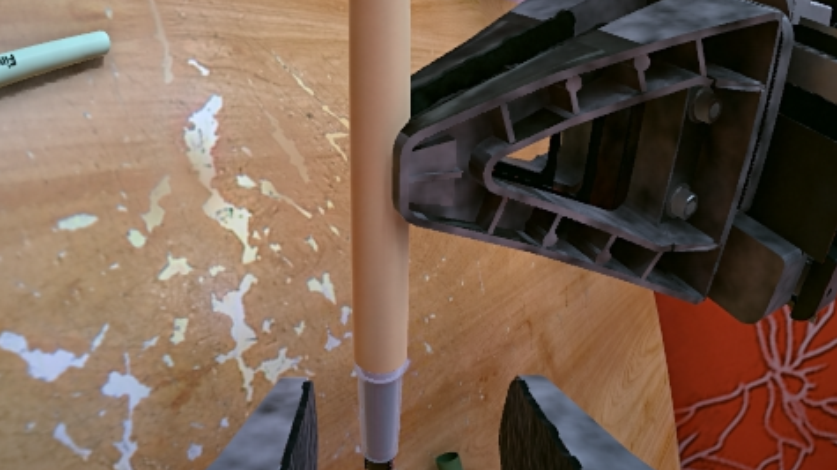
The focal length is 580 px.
Query: can u tell if the spot at pixel (x=81, y=224) is left or right of gripper
Result: left
Query: How far am I from the spot at pixel (x=356, y=166), measured at the fingertips (centimeters)? Just the number.
Result: 4.1
Query: Say the depth of the spot at pixel (x=81, y=224). Give it in centimeters. Just the number.
Result: 17.9
